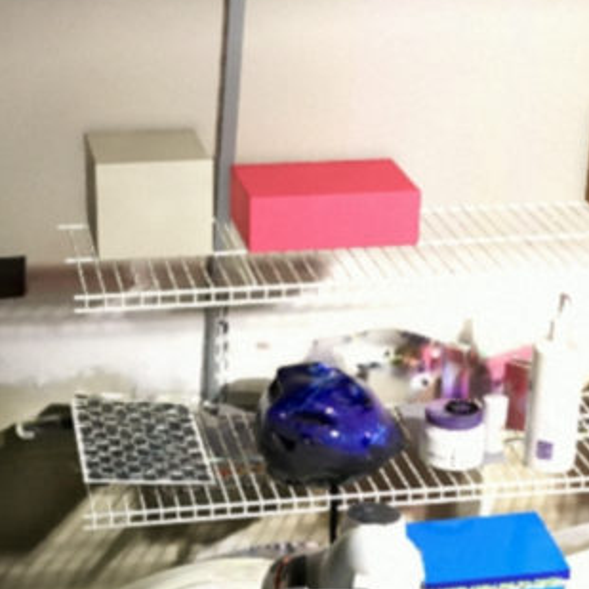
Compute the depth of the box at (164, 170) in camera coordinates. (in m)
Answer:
2.32 metres.
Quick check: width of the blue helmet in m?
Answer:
Somewhere near 0.21 metres.
